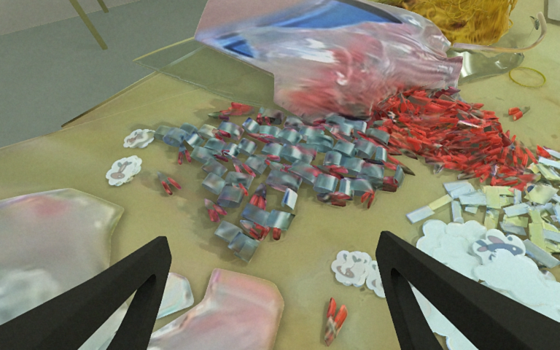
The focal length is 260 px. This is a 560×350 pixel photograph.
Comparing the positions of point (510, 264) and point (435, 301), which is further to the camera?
point (510, 264)

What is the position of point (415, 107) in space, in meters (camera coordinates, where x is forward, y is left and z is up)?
(0.371, -0.192, 0.096)

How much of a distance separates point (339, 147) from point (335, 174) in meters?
0.040

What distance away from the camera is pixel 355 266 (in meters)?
0.261

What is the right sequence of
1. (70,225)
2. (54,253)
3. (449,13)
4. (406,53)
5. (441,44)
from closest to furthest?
(54,253), (70,225), (406,53), (441,44), (449,13)

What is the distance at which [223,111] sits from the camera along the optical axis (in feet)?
1.280

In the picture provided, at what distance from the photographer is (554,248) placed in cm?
25.1

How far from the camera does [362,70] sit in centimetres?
36.5

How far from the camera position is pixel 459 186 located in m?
0.301

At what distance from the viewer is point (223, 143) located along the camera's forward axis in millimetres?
355

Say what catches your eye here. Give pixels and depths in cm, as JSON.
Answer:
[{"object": "red-handled clip", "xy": [332, 332], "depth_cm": 23.1}]

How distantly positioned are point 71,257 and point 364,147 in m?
0.350

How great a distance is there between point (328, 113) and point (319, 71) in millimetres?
70

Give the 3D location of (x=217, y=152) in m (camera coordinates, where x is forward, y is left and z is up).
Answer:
(0.353, 0.084, 0.030)

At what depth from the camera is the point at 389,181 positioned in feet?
1.013

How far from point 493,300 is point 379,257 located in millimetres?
49

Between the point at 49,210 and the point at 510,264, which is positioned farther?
the point at 49,210

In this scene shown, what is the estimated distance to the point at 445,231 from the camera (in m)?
0.270
